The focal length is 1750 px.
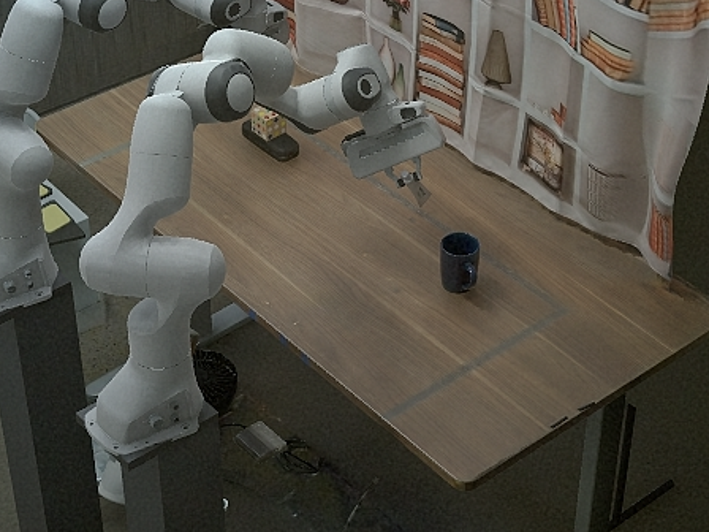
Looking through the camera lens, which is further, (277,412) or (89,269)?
(277,412)

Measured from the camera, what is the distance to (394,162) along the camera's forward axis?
137.91 inches

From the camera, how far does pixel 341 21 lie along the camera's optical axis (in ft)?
13.334

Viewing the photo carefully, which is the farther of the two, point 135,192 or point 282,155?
point 282,155

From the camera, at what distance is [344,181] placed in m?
3.851

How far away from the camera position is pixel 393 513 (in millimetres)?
4256

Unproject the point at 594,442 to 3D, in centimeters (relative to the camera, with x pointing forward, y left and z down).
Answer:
(344.8, -47.4, 34.9)

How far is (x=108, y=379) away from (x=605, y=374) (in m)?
1.662

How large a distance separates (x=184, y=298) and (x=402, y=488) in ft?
4.716

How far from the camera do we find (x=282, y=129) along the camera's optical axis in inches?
154.03

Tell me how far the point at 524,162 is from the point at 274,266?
59.8cm

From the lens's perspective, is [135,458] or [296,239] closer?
[135,458]

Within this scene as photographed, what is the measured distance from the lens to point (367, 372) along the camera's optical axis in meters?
3.368

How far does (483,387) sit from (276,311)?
46.1cm

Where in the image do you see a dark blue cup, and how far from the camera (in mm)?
(464, 273), 3505 mm

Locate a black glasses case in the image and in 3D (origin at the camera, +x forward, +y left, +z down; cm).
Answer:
[287,151], at (388.5, 15.0, -25.5)

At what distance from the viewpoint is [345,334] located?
3454 mm

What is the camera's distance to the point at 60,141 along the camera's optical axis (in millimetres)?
3967

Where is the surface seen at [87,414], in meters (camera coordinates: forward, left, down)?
(3.248, 0.495, 0.274)
